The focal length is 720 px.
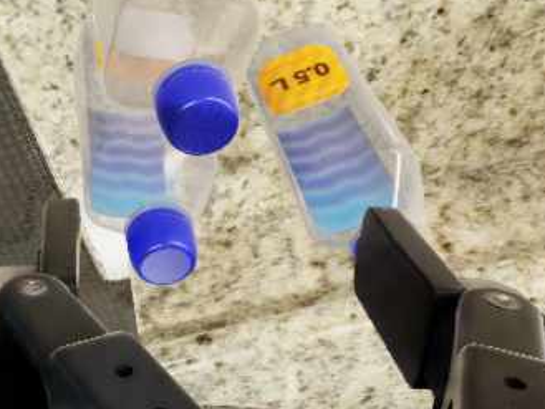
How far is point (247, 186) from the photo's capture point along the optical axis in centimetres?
54.5

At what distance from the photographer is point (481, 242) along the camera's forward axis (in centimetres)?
54.0

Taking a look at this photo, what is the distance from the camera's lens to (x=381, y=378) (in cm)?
54.2

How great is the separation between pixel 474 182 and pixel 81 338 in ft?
1.662

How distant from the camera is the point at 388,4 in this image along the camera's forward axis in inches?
18.51

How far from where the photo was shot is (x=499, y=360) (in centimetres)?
10.8

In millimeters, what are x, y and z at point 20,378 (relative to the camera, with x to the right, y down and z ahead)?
(-40, 28, 111)

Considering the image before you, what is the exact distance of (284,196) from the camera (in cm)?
56.1

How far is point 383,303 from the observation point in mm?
160

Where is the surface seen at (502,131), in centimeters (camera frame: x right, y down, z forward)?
(15.5, -5.3, 57.0)

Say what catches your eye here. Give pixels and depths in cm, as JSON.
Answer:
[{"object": "clear bottle", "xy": [342, 143], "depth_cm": 38.0}]

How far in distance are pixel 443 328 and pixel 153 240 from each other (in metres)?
0.186

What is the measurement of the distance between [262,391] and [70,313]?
1.414 feet

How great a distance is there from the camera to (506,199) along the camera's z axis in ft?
1.851
